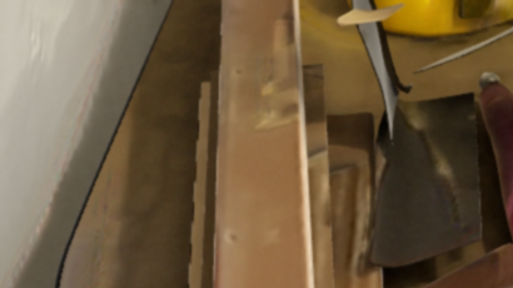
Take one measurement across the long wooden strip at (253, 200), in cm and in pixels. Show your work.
True size ≈ 3.7 cm
Opposite edges: (215, 200), (309, 200)
Apparent size = 309 - 215 = 94 px
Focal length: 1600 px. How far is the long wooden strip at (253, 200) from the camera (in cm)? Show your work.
Depth = focal length · true size / apparent size = 1600 · 3.7 / 94 = 63.0 cm
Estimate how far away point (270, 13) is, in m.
0.753
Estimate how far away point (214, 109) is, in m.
0.736
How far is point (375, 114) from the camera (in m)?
0.812
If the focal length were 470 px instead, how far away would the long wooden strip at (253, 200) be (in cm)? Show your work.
Depth = focal length · true size / apparent size = 470 · 3.7 / 94 = 18.5 cm
